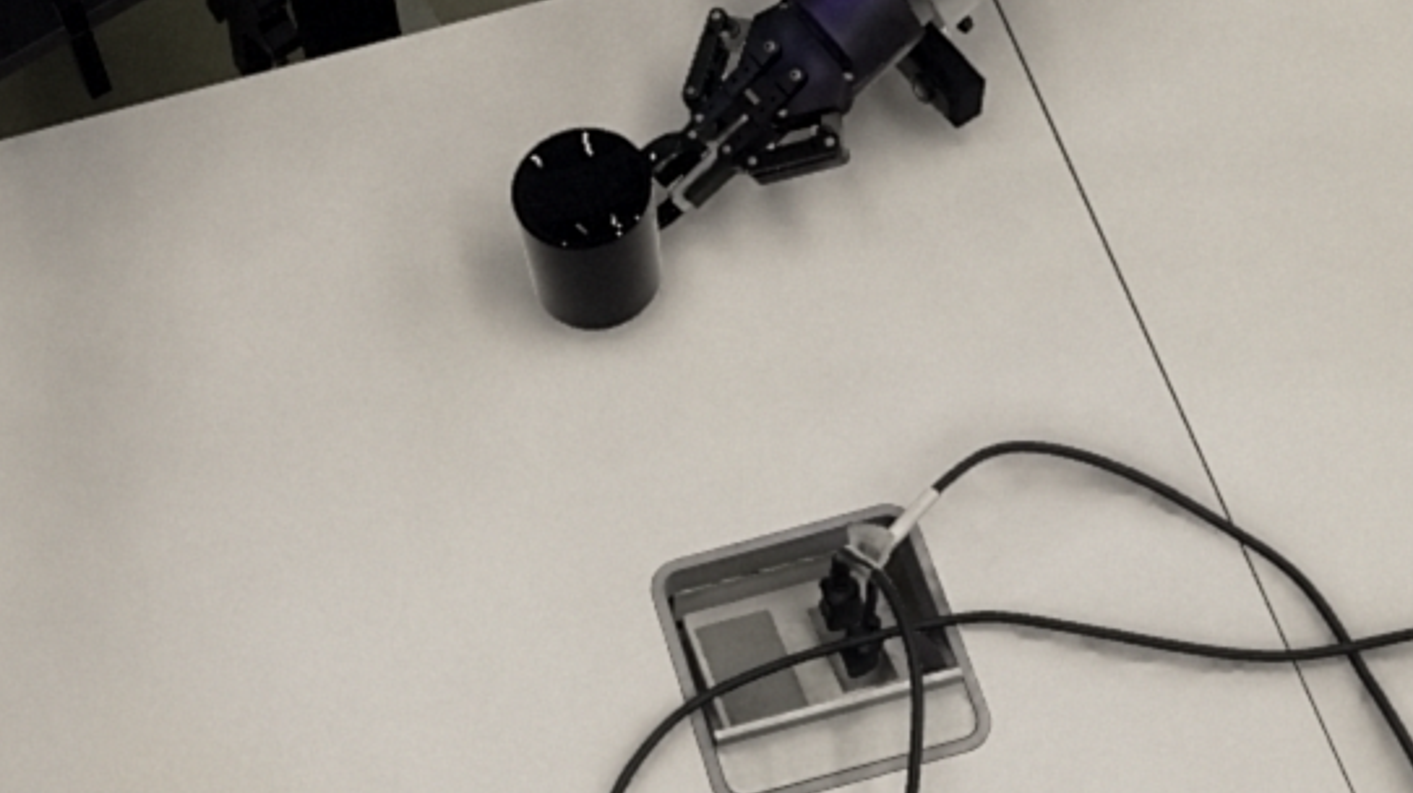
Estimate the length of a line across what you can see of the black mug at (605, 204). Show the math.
Physical size ≈ 12.2 cm
Opposite edges: (601, 330), (608, 130)
Apparent size = sqrt((608 - 601)^2 + (330 - 130)^2) = 200 px
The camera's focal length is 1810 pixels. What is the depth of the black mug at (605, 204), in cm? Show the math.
Distance = focal length * physical size / apparent size = 1810 * 12.2 / 200 = 110.4 cm
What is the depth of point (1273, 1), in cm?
118.2
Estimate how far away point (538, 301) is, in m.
1.137
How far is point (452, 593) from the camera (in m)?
1.069
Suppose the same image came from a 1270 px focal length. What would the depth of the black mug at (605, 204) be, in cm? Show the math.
Distance = focal length * physical size / apparent size = 1270 * 12.2 / 200 = 77.5 cm
